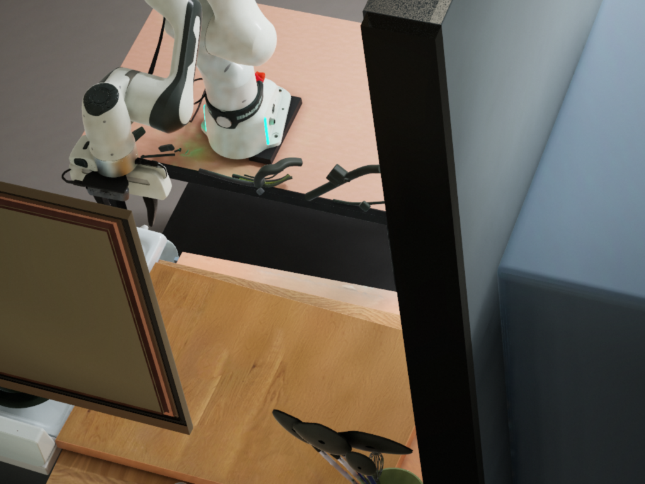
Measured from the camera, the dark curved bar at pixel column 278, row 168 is 447 cm away.
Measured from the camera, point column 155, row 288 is 424 cm away.
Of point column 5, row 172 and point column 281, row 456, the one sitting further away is point column 5, row 172.
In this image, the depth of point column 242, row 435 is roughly 399 cm.
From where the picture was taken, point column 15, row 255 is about 321 cm away.
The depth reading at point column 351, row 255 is 512 cm.
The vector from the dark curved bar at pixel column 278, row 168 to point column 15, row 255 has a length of 133 cm.
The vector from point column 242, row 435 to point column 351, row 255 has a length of 120 cm.
